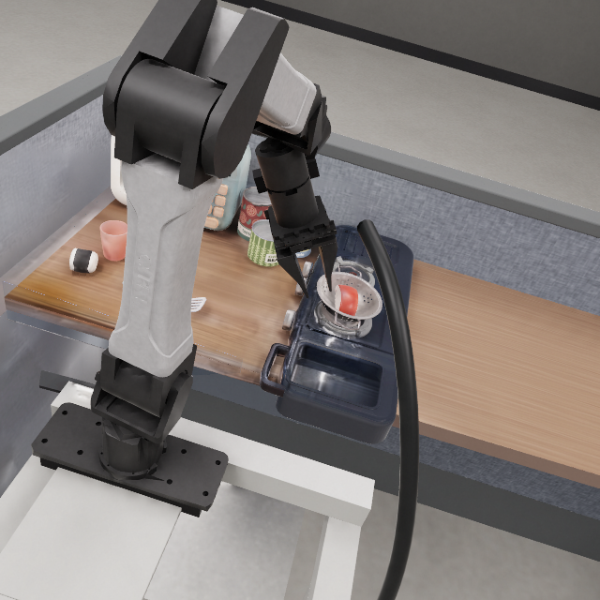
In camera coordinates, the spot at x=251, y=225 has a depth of 984 millimeters.
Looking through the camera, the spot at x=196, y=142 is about 386 millimeters away.
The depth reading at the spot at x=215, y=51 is 436 millimeters.
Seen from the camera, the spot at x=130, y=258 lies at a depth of 463 millimeters.
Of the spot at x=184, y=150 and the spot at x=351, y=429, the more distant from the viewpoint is the spot at x=351, y=429.
